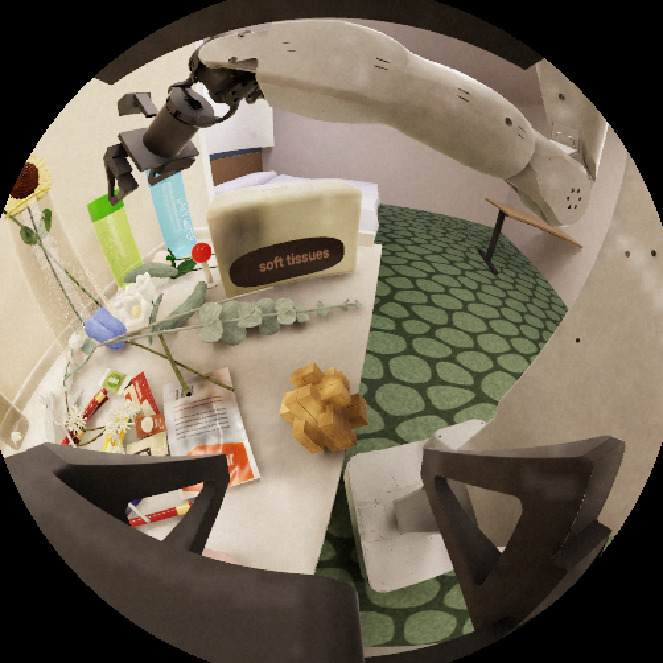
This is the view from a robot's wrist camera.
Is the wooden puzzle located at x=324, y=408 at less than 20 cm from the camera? Yep
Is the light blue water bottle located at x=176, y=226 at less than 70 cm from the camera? Yep
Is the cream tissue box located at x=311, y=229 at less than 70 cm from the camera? Yep
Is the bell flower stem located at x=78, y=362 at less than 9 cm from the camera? Nope
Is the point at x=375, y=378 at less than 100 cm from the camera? Nope
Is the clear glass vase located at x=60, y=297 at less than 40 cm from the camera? Yep
